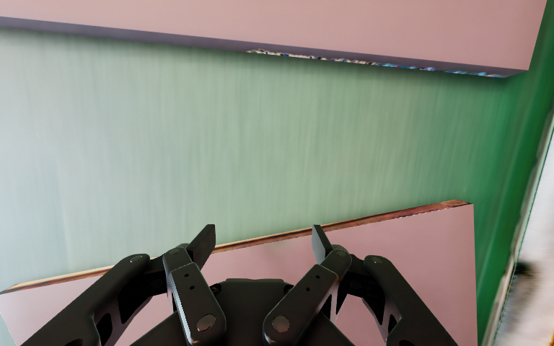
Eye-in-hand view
The distance between the lens and the point at (53,117) is 19.7 centimetres.
From the camera's viewpoint, the farther of the point at (441,193) and the point at (193,47) is the point at (441,193).
The point at (526,295) is at a depth of 22.3 centimetres.
From where the picture was taken, the point at (451,143) is about 21.0 centimetres away.
The estimated depth of the point at (170,148) from the camera is 20.5 centimetres.
The camera sees the point at (135,179) at a depth of 20.9 centimetres.
